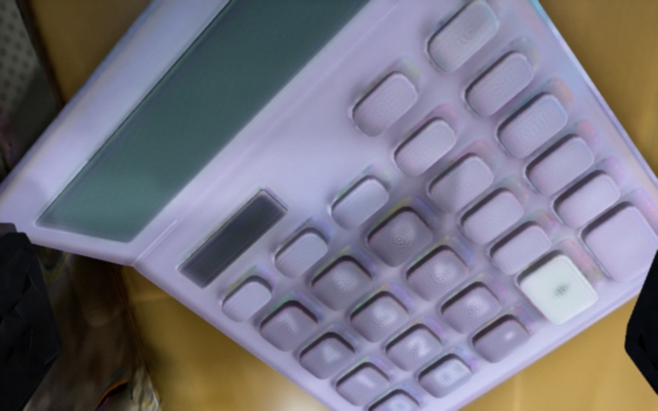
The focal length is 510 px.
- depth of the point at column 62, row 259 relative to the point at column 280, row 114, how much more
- around 2.1 centimetres
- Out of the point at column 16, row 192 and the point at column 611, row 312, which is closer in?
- the point at column 16, row 192
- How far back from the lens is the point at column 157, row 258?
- around 13.4 centimetres
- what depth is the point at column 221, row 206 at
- around 12.7 centimetres
